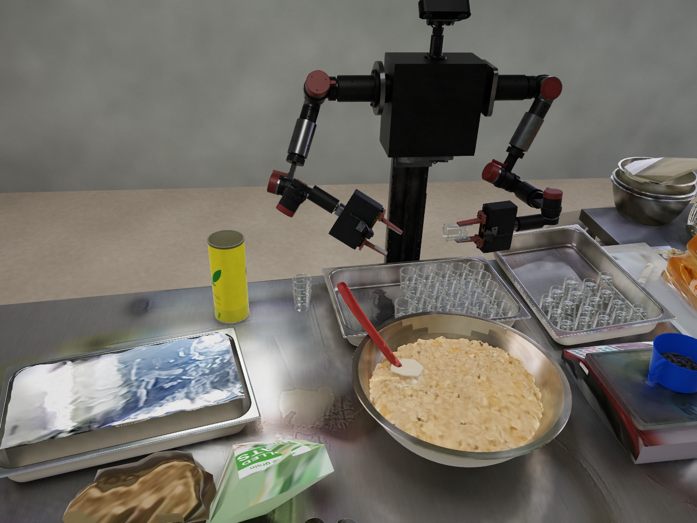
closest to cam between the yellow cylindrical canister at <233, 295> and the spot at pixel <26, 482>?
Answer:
The spot at pixel <26, 482>.
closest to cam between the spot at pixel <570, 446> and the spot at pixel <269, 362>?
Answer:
The spot at pixel <570, 446>.
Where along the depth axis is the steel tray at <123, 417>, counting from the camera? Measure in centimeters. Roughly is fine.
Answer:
125 cm.
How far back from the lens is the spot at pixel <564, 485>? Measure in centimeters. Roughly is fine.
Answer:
119 cm.
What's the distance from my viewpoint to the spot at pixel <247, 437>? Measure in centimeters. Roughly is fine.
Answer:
127 cm.
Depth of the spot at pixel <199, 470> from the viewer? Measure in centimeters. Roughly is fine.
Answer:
113 cm.
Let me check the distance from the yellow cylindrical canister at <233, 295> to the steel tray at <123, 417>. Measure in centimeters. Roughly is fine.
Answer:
43 cm.
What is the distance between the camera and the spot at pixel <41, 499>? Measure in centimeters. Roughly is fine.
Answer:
113 cm.
